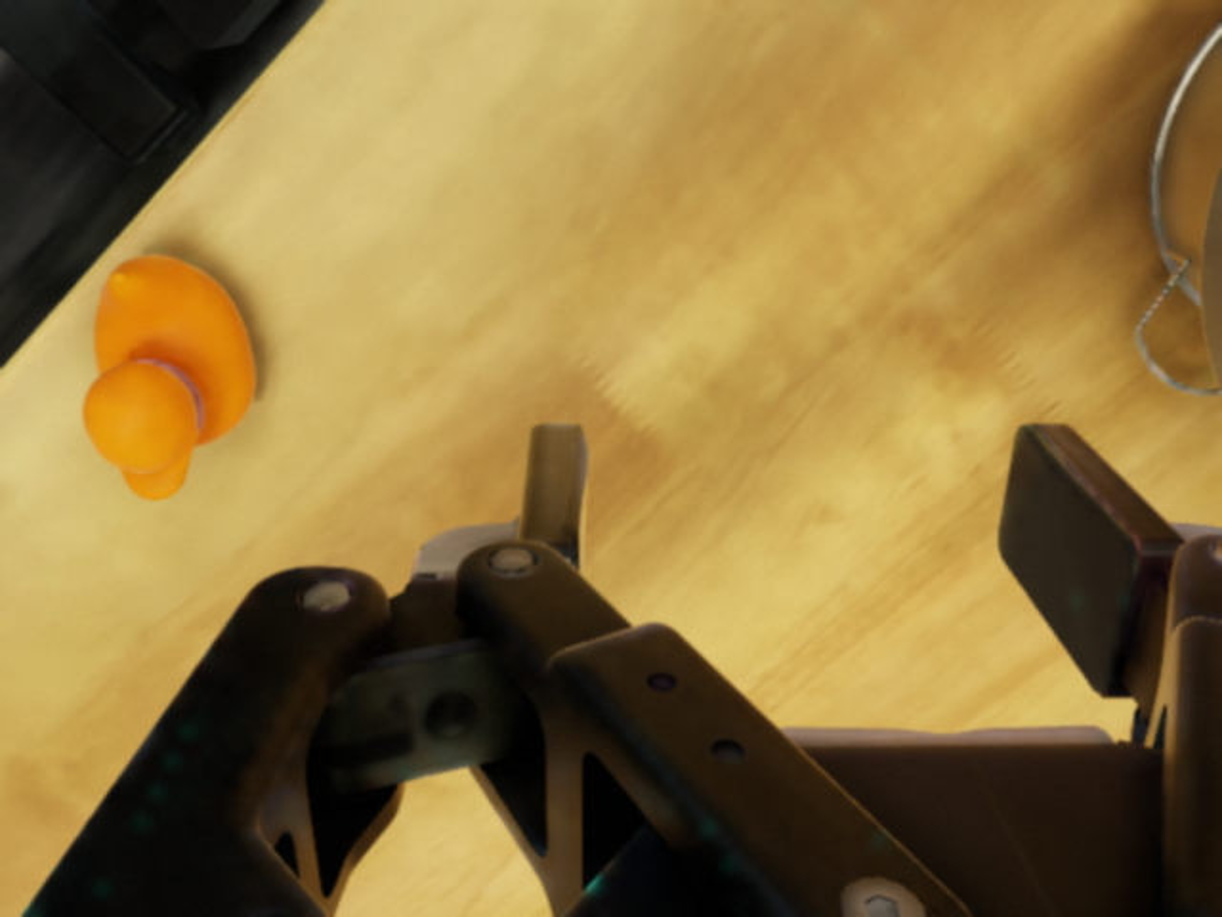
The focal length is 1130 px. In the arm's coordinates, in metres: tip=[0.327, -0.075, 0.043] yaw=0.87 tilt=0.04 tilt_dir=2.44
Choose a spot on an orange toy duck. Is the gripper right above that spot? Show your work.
Orange toy duck: pixel (146, 318)
Going straight down, the gripper lands at: (702, 272)
Gap right in the image ≈ -0.131 m
Gap up in the image ≈ -0.005 m
Image right, in the arm's axes = (cos(yaw), sin(yaw)) = (cos(0.87), sin(0.87)) = (0.645, 0.764)
Image up, in the arm's axes = (-sin(yaw), cos(yaw)) = (-0.764, 0.645)
Move = gap right × image right + gap up × image up = -0.131 × (0.645, 0.764) + (-0.005) × (-0.764, 0.645) = (-0.081, -0.103) m
Target = tip + move = (0.327, -0.075) + (-0.081, -0.103) = (0.246, -0.178) m
Length of the move = √((-0.081)² + (-0.103)²) = 0.131 m
Lined up (within 0.02 m)? 0.131 ≥ 0.02, so no
